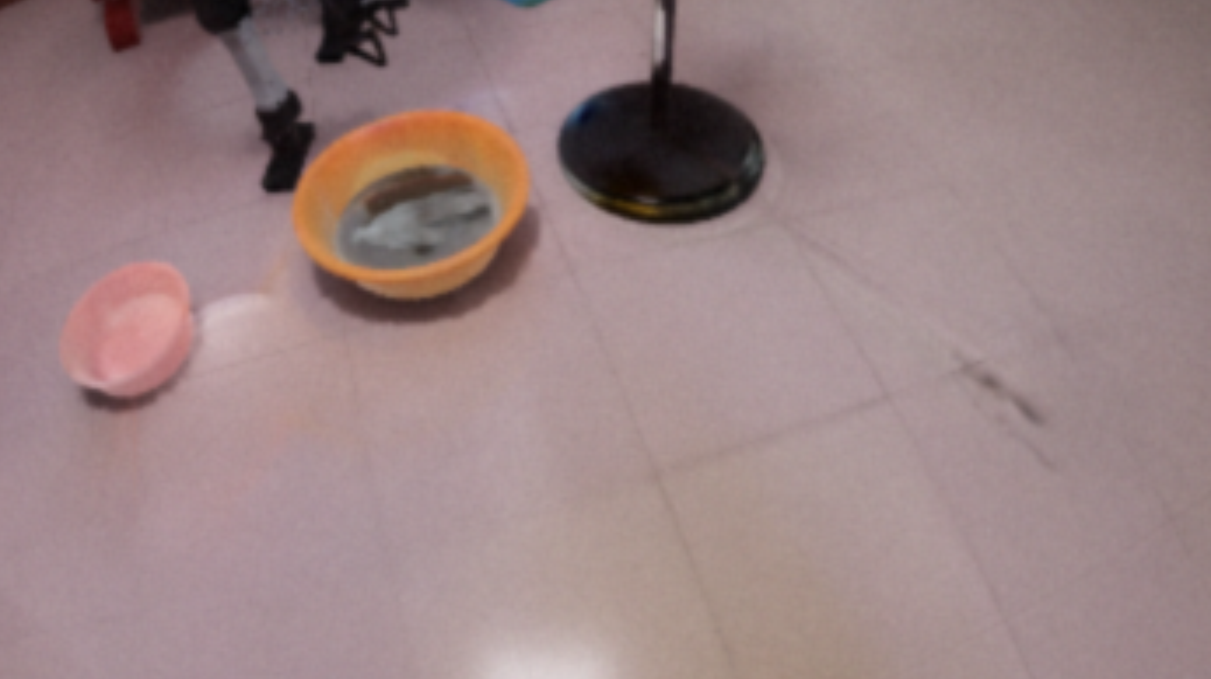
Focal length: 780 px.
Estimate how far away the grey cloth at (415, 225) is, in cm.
139.9
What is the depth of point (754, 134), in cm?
146.3
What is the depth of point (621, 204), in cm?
138.2
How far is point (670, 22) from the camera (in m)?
1.237
